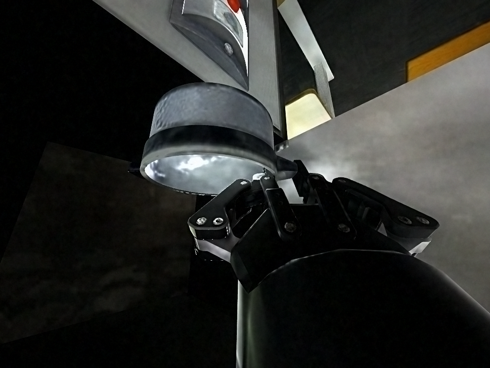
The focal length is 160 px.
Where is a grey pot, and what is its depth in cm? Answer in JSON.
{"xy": [183, 139], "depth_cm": 10.2}
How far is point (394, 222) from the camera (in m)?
0.084
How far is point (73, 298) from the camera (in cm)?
25.2
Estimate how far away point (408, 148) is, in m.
0.143
